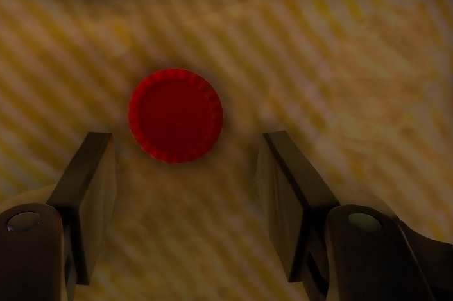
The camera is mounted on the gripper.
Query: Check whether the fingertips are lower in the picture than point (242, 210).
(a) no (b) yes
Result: a
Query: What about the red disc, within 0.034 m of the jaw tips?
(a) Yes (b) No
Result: a
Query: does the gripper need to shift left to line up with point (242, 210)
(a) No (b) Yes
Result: a
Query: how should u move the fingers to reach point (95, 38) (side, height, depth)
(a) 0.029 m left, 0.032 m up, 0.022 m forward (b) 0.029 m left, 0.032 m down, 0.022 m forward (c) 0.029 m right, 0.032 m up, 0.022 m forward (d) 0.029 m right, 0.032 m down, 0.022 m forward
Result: a
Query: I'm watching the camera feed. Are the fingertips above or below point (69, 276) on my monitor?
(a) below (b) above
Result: b
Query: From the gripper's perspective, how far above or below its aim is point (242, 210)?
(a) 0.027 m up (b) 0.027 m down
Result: b
